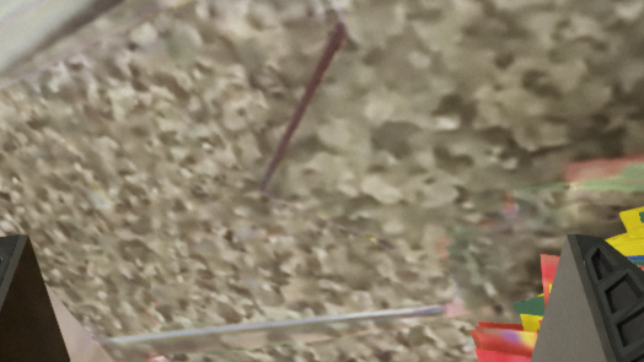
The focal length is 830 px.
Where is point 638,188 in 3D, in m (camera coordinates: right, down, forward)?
(0.106, 0.002, 0.279)

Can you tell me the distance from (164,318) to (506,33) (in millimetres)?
225

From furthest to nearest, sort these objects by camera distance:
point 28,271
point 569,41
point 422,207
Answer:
1. point 422,207
2. point 569,41
3. point 28,271

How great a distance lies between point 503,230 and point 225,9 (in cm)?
12.8

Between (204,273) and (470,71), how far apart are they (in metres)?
0.162

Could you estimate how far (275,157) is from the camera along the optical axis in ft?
1.044

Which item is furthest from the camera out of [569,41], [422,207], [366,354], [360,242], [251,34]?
[366,354]

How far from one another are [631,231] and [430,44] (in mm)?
92

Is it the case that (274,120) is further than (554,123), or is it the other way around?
(274,120)

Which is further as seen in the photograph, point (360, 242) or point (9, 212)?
point (9, 212)

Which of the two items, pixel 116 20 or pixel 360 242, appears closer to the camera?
pixel 116 20

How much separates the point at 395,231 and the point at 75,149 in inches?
5.43

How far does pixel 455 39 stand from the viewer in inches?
10.47

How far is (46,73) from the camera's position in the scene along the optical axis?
32.7 cm

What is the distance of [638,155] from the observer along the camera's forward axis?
0.272m

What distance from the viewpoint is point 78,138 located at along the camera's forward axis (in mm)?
343

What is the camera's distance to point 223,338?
0.397 metres

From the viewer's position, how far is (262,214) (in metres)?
0.339

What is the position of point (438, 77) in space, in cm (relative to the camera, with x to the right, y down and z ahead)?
(3.9, -3.4, 27.6)

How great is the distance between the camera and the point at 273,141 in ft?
1.030

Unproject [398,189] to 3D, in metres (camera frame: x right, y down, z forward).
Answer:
(0.029, 0.003, 0.310)

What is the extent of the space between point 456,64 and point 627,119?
5.7cm

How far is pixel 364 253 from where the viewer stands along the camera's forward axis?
0.335 meters
